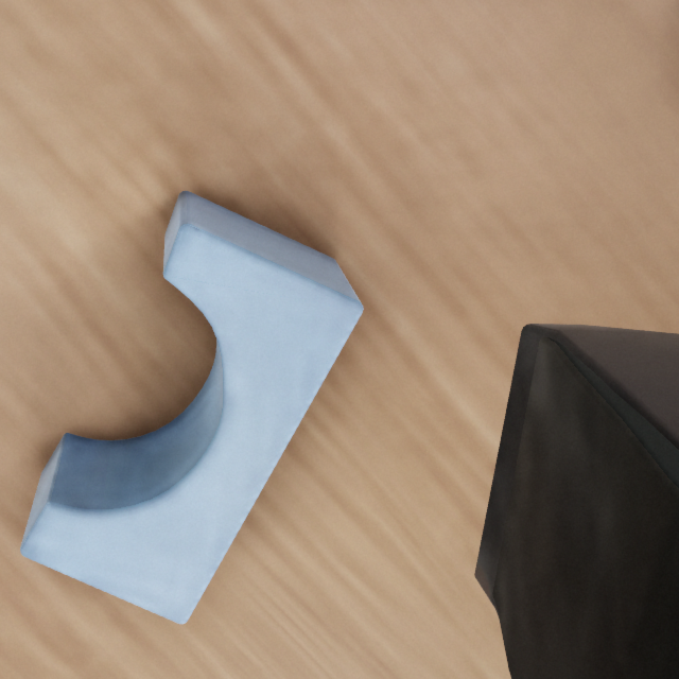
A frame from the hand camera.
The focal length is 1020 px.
Relative to my fingertips, how far to the side is the blue block at pixel (151, 535)? Answer: 0.4 centimeters left.
In the gripper frame, what's the up/down move from the current aim to the blue block at pixel (151, 535)? Answer: 6.4 centimeters down.
Check the wrist cam and decide if the hand goes up or down to aim at point (433, 547). Answer: Down.
What is the distance that the fingertips are from point (133, 577)? Answer: Approx. 9.4 centimeters.
distance left right from fingers to point (433, 547)? Answer: 5.0 centimeters right.
